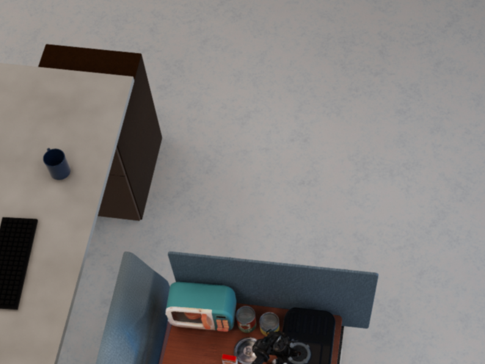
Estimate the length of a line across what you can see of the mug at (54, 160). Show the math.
Physical span ≈ 12.3 cm
Edge pixels: (49, 147), (63, 178)
Span in pixels = √((63 - 49)² + (178 - 147)²) = 34 px
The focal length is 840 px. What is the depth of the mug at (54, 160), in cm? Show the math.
Depth = focal length · physical span / span in pixels = 840 · 12.3 / 34 = 303.9 cm
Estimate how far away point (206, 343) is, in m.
2.89
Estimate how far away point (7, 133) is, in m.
3.25
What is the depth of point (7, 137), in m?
3.25
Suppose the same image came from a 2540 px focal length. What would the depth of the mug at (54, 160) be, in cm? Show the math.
Depth = focal length · physical span / span in pixels = 2540 · 12.3 / 34 = 918.9 cm
